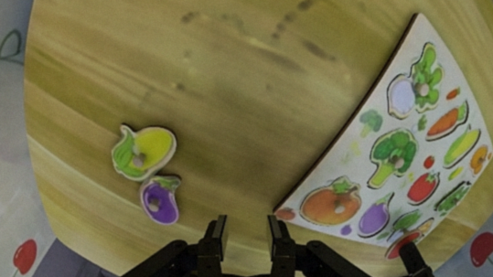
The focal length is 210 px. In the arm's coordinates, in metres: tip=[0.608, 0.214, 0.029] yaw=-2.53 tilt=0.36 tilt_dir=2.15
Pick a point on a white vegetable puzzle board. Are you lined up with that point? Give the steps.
White vegetable puzzle board: pixel (434, 172)
Where the gripper would land: (247, 198)
Offset right in the picture ≈ 0.215 m
Offset up in the picture ≈ 0.019 m
Picture right, in the arm's axes = (cos(yaw), sin(yaw)) = (cos(-2.53), sin(-2.53)) = (-0.819, -0.574)
Picture up, in the arm's axes = (-sin(yaw), cos(yaw)) = (0.574, -0.819)
Move = offset right × picture right + offset up × picture up = 0.215 × (-0.819, -0.574) + 0.019 × (0.574, -0.819) = (-0.165, -0.139) m
New position = tip + move = (0.608, 0.214) + (-0.165, -0.139) = (0.443, 0.075) m
Distance to move = √((-0.165)² + (-0.139)²) = 0.216 m
Lined up (within 0.02 m)? 0.216 ≥ 0.02, so no
